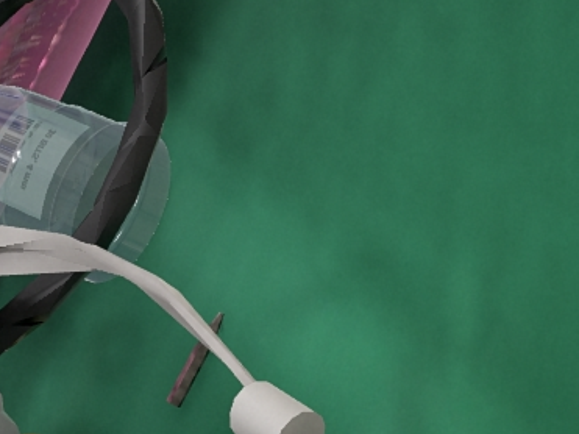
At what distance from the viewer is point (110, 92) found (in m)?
0.655

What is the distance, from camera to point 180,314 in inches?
9.83

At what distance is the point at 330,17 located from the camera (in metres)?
0.578

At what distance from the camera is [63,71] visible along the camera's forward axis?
0.645 m

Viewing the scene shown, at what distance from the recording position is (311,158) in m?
0.561

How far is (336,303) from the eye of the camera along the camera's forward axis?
1.739 ft

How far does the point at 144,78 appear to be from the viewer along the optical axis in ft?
1.143
